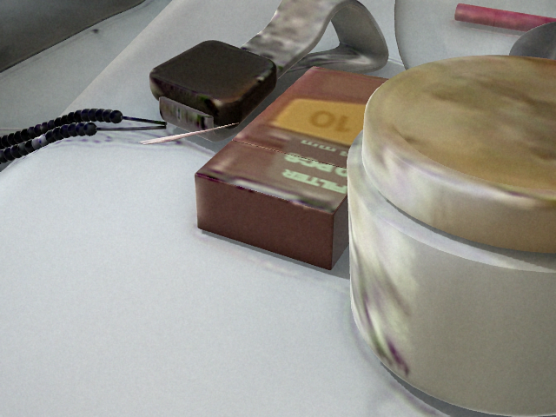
By my estimate, the black bead bracelet near (48, 135) is 28.4 cm from the camera.
Of the surface at (508, 76) and the surface at (413, 248), the one in front from the camera's view is the surface at (413, 248).
From where the picture was taken, the surface at (398, 179) is about 16.5 cm away.
From where the picture was taken, the surface at (113, 341) is about 20.1 cm away.
The camera is separated from the surface at (247, 100) by 27.2 cm.
In camera coordinates, the surface at (300, 200) has a depth of 21.8 cm.
From the black bead bracelet near (48, 135) to the surface at (113, 341) it is 10.6 cm.
